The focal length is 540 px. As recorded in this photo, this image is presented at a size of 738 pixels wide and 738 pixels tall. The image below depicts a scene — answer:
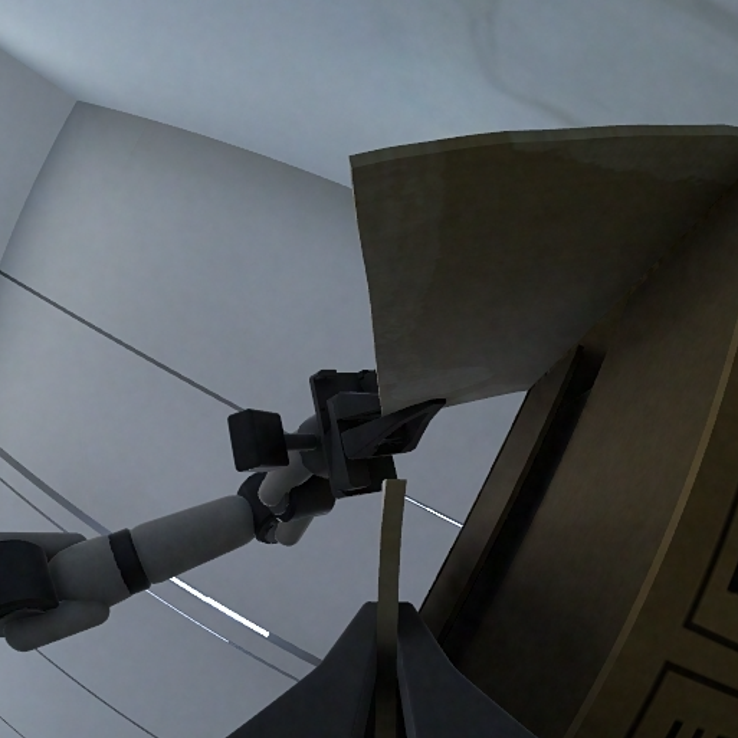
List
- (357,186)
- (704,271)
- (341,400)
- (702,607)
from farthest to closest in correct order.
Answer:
(341,400) > (704,271) > (357,186) > (702,607)

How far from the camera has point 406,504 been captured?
147.5cm

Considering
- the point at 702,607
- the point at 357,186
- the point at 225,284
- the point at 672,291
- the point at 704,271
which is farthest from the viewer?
the point at 225,284

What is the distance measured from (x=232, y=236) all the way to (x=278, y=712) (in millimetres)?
1655

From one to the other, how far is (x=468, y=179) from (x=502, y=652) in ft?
0.441

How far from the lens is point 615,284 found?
207mm

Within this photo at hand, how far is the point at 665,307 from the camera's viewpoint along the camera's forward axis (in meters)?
0.160

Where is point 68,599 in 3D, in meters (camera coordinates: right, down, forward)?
(-0.283, 0.202, 0.411)

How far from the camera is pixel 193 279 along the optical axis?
1611 millimetres

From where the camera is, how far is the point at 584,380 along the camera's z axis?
332 mm

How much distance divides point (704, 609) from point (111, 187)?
2002 millimetres

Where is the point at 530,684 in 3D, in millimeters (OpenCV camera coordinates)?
(39, 76, 111)

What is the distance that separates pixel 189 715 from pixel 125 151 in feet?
6.623

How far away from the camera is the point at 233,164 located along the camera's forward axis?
1.605 m

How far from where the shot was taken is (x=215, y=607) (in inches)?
61.61

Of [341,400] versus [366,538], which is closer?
[341,400]

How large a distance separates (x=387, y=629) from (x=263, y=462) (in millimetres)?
289

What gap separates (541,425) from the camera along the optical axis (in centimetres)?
28.4

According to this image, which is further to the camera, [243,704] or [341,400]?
[243,704]

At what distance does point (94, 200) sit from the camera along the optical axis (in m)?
1.697

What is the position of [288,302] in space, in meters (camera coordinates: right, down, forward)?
(-0.235, -0.195, 1.554)

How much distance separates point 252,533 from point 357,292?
3.553 feet

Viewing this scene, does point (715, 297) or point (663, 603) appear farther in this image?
point (715, 297)
